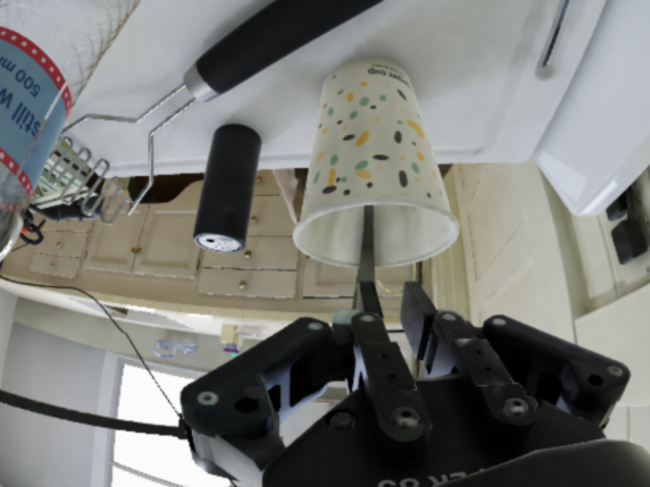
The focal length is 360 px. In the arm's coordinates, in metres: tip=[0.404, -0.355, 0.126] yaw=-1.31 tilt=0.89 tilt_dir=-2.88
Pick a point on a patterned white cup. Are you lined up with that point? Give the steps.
Patterned white cup: pixel (372, 111)
Going straight down, the gripper lands at: (375, 124)
Offset right in the image ≈ -0.008 m
Offset up in the image ≈ 0.032 m
Image right, in the arm's axes = (cos(yaw), sin(yaw)) = (cos(-1.31), sin(-1.31)) = (0.258, -0.966)
Image up, in the arm's axes = (-sin(yaw), cos(yaw)) = (0.966, 0.258)
Move = offset right × image right + offset up × image up = -0.008 × (0.258, -0.966) + 0.032 × (0.966, 0.258) = (0.029, 0.016) m
New position = tip + move = (0.404, -0.355) + (0.029, 0.016) = (0.433, -0.339) m
Length of the move = √(0.029² + 0.016²) = 0.033 m
Lined up (within 0.02 m)? 0.033 ≥ 0.02, so no
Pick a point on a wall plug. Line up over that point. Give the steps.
Wall plug: pixel (633, 246)
Going straight down, the gripper lands at: (375, 124)
Offset right in the image ≈ 0.220 m
Offset up in the image ≈ -0.032 m
Image right, in the arm's axes = (cos(yaw), sin(yaw)) = (cos(-1.31), sin(-1.31)) = (0.258, -0.966)
Image up, in the arm's axes = (-sin(yaw), cos(yaw)) = (0.966, 0.258)
Move = offset right × image right + offset up × image up = 0.220 × (0.258, -0.966) + (-0.032) × (0.966, 0.258) = (0.026, -0.221) m
New position = tip + move = (0.404, -0.355) + (0.026, -0.221) = (0.430, -0.576) m
Length of the move = √(0.026² + (-0.221)²) = 0.223 m
Lined up before the move (within 0.02 m)? 0.223 ≥ 0.02, so no
